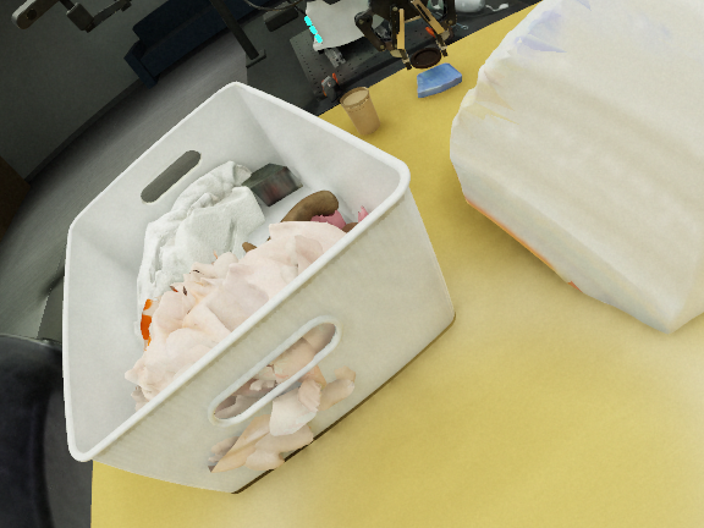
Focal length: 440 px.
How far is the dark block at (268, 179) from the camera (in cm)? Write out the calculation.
Real span ≈ 5.1 cm
Opposite edges: (261, 167), (281, 200)
Span in pixels = √((281 - 261)² + (200 - 167)²) = 39 px
Distance = focal length × real span / span in pixels = 440 × 5.1 / 39 = 57.5 cm
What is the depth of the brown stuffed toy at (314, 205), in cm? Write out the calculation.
Real span ≈ 5.6 cm
Opposite edges: (284, 215), (337, 198)
Span in pixels = √((337 - 284)² + (215 - 198)²) = 56 px
Distance = focal length × real span / span in pixels = 440 × 5.6 / 56 = 44.0 cm
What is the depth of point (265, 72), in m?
1.042
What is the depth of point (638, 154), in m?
0.198
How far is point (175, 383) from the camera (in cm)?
22.7
